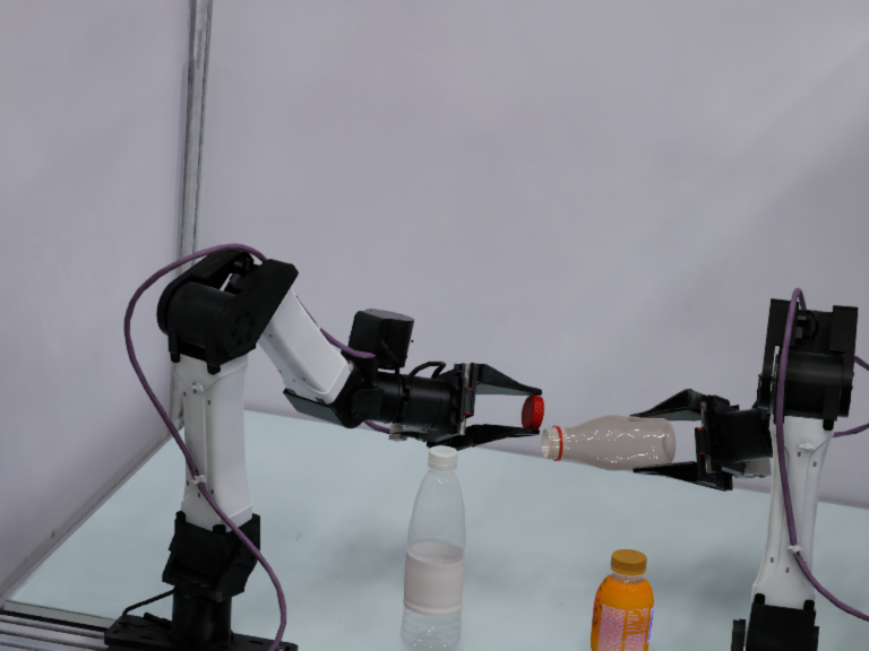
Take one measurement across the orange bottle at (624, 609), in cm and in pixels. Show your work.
Real size ≈ 6.6 cm
Edge pixels: (592, 607), (652, 611)
Size in the image = sqrt((652 - 592)^2 + (611 - 607)^2) = 60 px
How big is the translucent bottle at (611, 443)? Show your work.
Real size ≈ 15.2 cm
Edge pixels: (540, 443), (675, 443)
Size in the image = 675 - 540 = 135 px
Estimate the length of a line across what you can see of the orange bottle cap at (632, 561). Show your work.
Real size ≈ 3.9 cm
Edge pixels: (611, 561), (646, 561)
Size in the image = 646 - 611 = 35 px
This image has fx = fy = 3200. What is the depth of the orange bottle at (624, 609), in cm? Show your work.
Depth = focal length * real size / size in the image = 3200 * 6.6 / 60 = 352.0 cm
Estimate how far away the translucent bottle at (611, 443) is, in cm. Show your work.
Depth = focal length * real size / size in the image = 3200 * 15.2 / 135 = 360.3 cm
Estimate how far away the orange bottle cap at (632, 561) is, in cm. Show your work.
Depth = focal length * real size / size in the image = 3200 * 3.9 / 35 = 356.6 cm
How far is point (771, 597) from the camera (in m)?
3.248
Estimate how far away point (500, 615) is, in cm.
362.1
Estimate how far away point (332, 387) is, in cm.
344.6
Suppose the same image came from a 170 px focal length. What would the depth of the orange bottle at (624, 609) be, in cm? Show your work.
Depth = focal length * real size / size in the image = 170 * 6.6 / 60 = 18.7 cm
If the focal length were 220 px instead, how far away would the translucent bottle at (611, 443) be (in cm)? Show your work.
Depth = focal length * real size / size in the image = 220 * 15.2 / 135 = 24.8 cm
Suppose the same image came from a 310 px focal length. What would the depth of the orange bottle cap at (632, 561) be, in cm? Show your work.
Depth = focal length * real size / size in the image = 310 * 3.9 / 35 = 34.5 cm
